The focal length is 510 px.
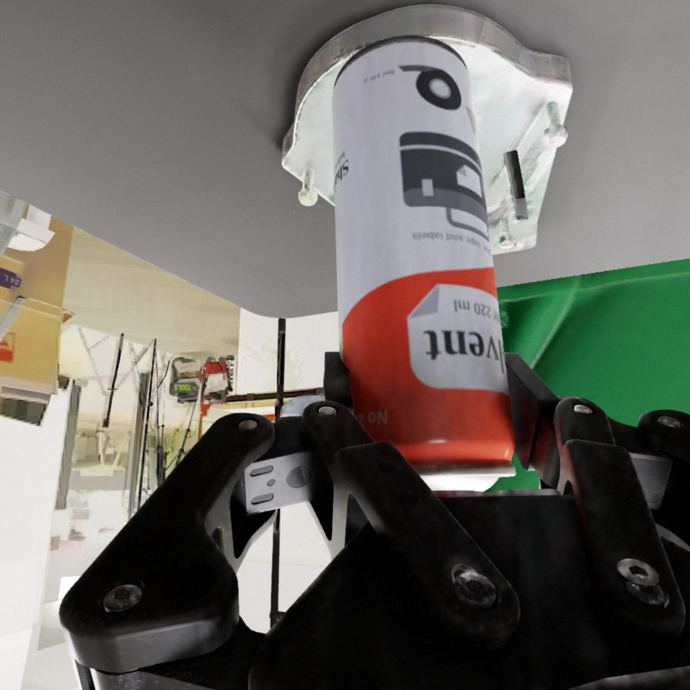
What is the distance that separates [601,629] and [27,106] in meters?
0.399

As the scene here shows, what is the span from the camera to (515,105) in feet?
0.974

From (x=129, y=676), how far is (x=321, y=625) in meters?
0.028

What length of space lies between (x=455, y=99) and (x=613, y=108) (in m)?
0.225

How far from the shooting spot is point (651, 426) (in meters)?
0.119

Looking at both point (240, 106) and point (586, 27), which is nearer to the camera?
point (586, 27)

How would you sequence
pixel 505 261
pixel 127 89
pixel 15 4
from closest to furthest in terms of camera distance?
pixel 15 4 → pixel 127 89 → pixel 505 261

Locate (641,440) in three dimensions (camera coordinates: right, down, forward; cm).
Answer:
(7.1, 2.3, 12.2)

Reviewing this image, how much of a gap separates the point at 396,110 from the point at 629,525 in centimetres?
13.3

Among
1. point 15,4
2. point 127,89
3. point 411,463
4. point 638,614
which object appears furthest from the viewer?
point 127,89

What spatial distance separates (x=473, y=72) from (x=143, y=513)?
0.274 m

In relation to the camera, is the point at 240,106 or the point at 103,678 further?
the point at 240,106

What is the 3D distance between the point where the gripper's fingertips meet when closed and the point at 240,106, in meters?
0.242

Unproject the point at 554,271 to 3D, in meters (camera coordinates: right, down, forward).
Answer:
(0.240, -0.085, 0.586)

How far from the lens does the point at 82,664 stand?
0.234 feet

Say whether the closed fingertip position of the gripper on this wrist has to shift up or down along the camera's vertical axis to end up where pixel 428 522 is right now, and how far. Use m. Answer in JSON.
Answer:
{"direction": "down", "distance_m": 0.018}

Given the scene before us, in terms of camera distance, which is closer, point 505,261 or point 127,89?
point 127,89

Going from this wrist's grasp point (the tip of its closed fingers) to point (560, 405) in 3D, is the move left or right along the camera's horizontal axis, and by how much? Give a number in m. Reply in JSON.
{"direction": "right", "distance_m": 0.030}

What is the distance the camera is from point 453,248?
0.148 metres

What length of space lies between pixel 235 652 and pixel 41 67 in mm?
342

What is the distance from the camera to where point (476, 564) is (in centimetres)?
7.4

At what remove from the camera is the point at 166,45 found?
11.04 inches

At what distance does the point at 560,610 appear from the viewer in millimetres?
74

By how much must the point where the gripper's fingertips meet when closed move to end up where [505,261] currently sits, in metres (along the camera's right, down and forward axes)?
(0.152, -0.101, 0.387)

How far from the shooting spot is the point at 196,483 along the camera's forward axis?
0.096m

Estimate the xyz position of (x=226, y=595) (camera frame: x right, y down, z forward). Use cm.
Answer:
(-1.7, 3.6, 7.4)

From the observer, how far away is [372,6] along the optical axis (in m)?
0.257
